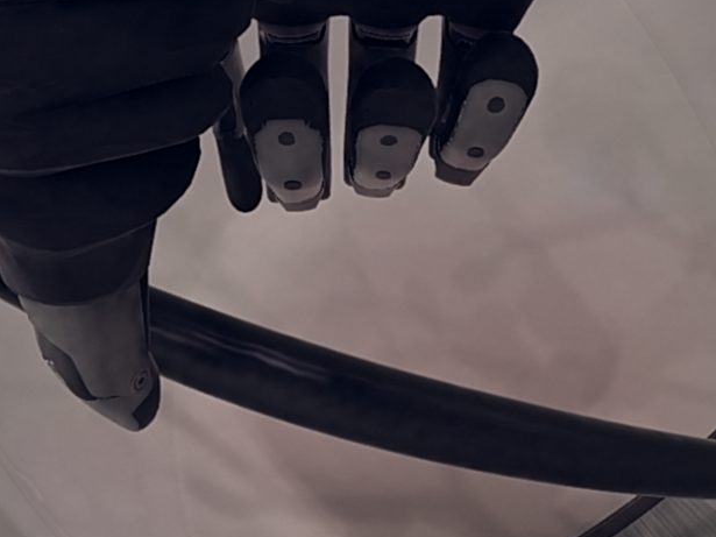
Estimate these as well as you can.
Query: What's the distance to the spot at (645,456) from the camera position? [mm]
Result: 110 millimeters
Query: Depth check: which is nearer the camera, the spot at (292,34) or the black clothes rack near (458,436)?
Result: The spot at (292,34)
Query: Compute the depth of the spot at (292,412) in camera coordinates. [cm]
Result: 10.5 centimeters
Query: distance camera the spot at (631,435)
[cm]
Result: 11.4 centimeters
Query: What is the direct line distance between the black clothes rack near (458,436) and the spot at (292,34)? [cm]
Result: 9.5 centimeters
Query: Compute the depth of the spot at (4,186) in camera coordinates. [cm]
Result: 2.5 centimeters
